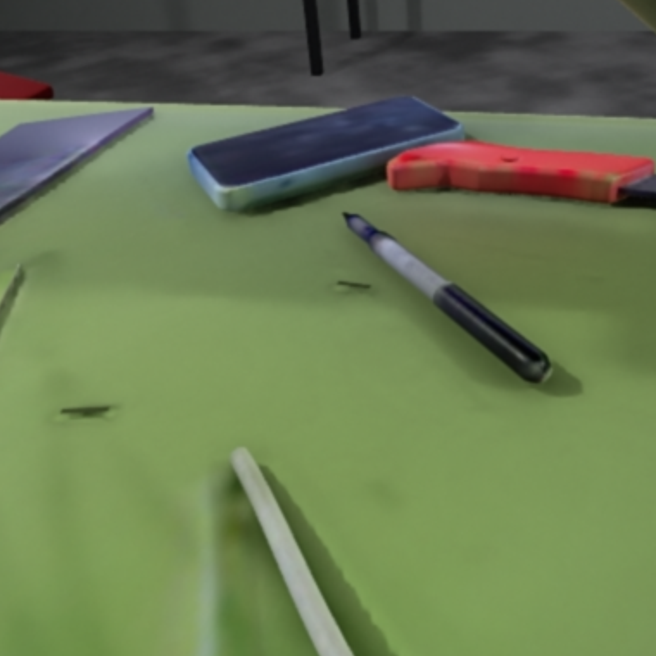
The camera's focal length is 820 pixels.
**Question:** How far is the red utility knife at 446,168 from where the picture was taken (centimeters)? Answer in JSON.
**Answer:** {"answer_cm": 42.1}

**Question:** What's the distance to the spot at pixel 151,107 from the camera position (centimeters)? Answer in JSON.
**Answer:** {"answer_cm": 56.8}

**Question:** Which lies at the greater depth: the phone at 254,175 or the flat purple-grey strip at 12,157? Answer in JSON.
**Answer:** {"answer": "flat purple-grey strip"}

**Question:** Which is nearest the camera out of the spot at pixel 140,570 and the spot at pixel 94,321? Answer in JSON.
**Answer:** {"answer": "spot at pixel 140,570"}

